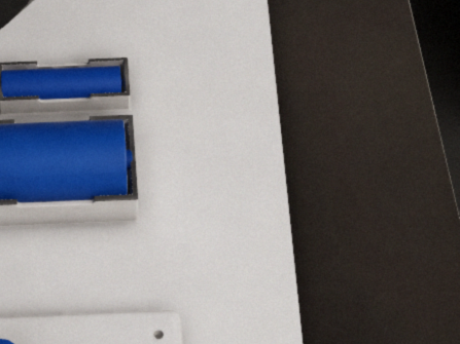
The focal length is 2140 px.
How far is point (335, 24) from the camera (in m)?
0.923
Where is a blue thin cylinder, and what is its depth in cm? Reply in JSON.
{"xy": [73, 88], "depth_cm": 88.5}
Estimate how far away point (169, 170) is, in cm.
88.1
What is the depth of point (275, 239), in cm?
86.5
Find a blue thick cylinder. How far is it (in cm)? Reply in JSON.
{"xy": [6, 170], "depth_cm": 84.7}
